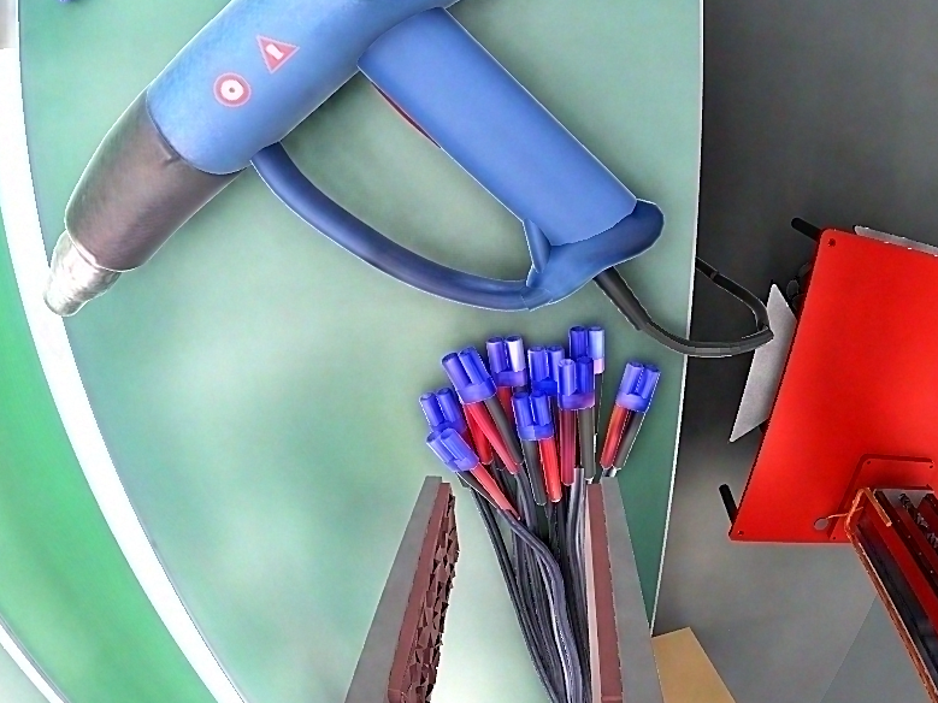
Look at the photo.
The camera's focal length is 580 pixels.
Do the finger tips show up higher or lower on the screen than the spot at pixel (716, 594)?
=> higher
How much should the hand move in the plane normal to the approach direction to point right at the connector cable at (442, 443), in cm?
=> 4.9 cm left and 7.2 cm down
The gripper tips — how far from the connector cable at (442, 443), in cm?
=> 16.6 cm
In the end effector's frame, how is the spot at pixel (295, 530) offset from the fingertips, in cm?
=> 16.2 cm left, 15.5 cm down and 16.3 cm forward
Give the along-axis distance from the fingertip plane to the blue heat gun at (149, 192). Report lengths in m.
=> 0.092 m
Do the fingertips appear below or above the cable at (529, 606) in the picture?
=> above
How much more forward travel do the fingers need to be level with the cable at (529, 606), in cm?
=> 15.7 cm
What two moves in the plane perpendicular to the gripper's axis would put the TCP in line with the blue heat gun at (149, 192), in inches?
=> 5.9 in left and 2.8 in up
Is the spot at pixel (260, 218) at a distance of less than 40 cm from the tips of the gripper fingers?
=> yes
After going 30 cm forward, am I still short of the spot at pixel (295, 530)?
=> no
